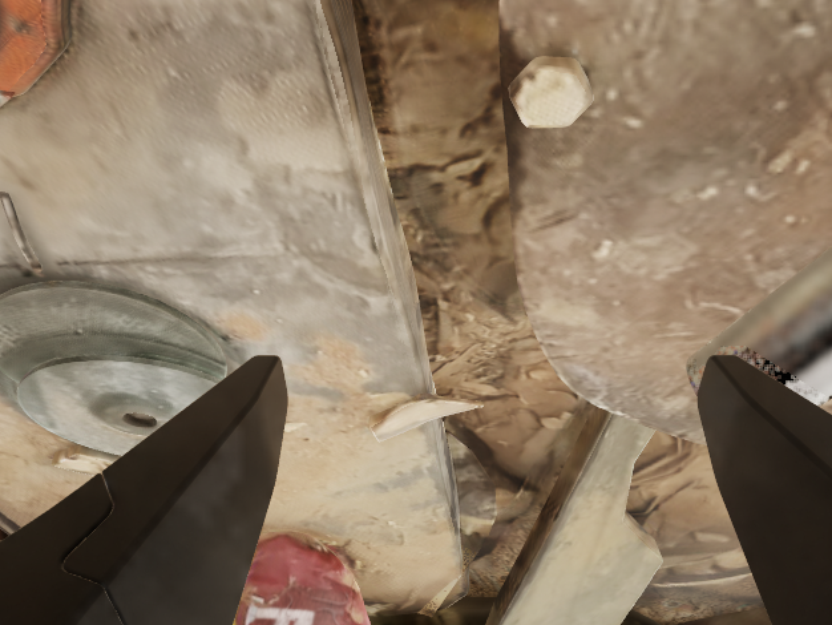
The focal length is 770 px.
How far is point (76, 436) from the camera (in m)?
0.488
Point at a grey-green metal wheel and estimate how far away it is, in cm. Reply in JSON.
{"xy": [130, 326], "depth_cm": 39.9}
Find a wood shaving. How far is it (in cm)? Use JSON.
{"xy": [425, 407], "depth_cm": 45.9}
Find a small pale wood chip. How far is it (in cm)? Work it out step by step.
Pixel: (541, 87)
Edges: (533, 60), (568, 125)
Size in the image = sqrt((568 - 533)^2 + (125 - 60)^2) = 74 px
Physical size: about 1.8 cm
Depth = focal length * physical size / size in the image = 770 * 1.8 / 74 = 18.7 cm
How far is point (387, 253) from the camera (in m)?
0.354
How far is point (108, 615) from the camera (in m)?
0.070
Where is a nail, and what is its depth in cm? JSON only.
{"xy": [33, 261], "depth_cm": 36.4}
